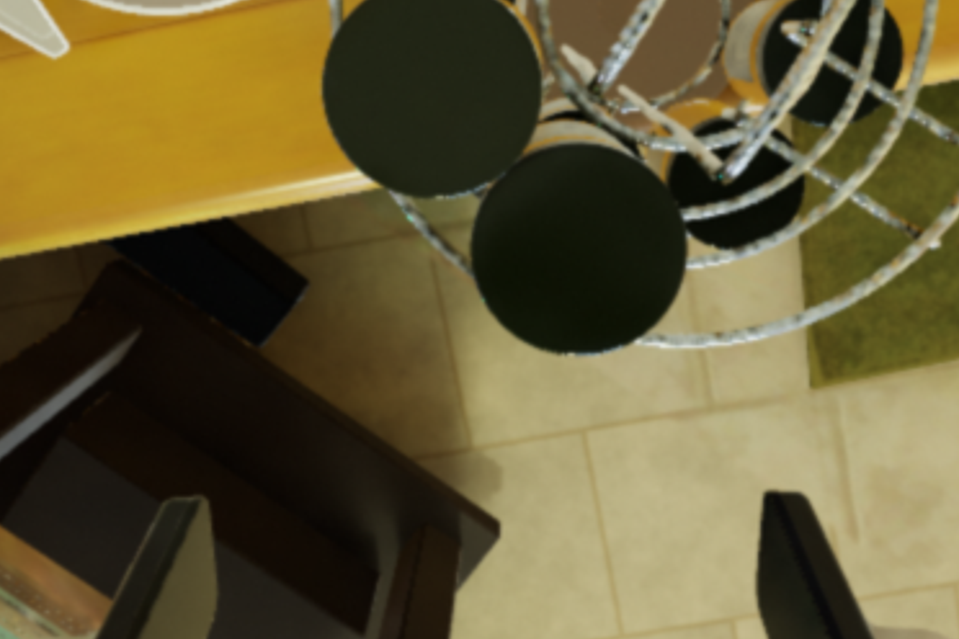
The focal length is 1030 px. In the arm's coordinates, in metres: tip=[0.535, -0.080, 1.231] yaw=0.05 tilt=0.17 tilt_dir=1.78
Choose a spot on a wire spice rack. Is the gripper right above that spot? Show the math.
Wire spice rack: pixel (650, 29)
Spot straight below the gripper: (522, 91)
Gap right in the image ≈ 0.057 m
Gap up in the image ≈ 0.078 m
Image right, in the arm's axes = (cos(yaw), sin(yaw)) = (cos(0.05), sin(0.05)) = (0.999, 0.050)
Image up, in the arm's axes = (-sin(yaw), cos(yaw)) = (-0.050, 0.999)
Move = gap right × image right + gap up × image up = 0.057 × (0.999, 0.050) + 0.078 × (-0.050, 0.999) = (0.053, 0.081) m
New position = tip + move = (0.535, -0.080) + (0.053, 0.081) = (0.588, 0.001) m
Length of the move = √(0.053² + 0.081²) = 0.097 m
Lined up (within 0.02 m)? 0.097 ≥ 0.02, so no
